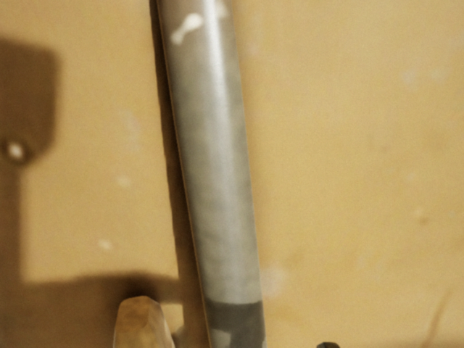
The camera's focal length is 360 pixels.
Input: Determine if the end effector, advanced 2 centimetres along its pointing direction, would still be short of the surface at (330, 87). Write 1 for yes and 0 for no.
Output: 1
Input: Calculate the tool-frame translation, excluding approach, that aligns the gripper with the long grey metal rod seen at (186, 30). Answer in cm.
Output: 1.6 centimetres left, then 8.1 centimetres up
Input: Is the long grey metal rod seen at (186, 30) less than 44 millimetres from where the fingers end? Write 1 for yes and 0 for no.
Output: 0
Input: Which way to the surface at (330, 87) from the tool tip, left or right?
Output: right
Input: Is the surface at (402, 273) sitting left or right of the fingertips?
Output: right
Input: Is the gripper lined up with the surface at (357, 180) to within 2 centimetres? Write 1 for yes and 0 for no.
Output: 0
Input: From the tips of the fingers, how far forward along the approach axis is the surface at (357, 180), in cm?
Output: 3.6 centimetres
